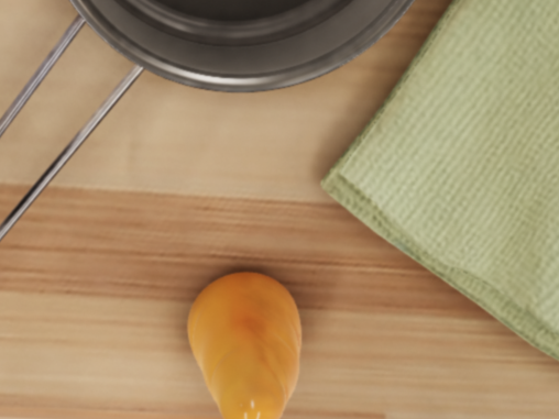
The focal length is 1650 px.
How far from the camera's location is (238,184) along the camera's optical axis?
43.6cm

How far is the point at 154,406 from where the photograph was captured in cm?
45.6

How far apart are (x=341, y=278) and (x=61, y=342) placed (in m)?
0.078

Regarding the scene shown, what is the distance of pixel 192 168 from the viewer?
1.421 feet

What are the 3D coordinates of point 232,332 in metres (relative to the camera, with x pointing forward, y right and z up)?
(0.417, -0.012, -0.031)

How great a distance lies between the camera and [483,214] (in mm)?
436

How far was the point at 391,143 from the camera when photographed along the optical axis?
428 mm

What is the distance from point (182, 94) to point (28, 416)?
10.1 centimetres

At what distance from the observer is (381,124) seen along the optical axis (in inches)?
16.77

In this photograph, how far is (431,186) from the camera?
433 mm

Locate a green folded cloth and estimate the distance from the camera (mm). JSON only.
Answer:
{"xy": [534, 153], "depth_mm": 433}

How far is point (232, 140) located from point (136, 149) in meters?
0.025

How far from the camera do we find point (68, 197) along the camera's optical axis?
43.2 centimetres

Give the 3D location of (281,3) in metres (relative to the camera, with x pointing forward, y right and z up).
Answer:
(0.418, 0.000, 0.052)
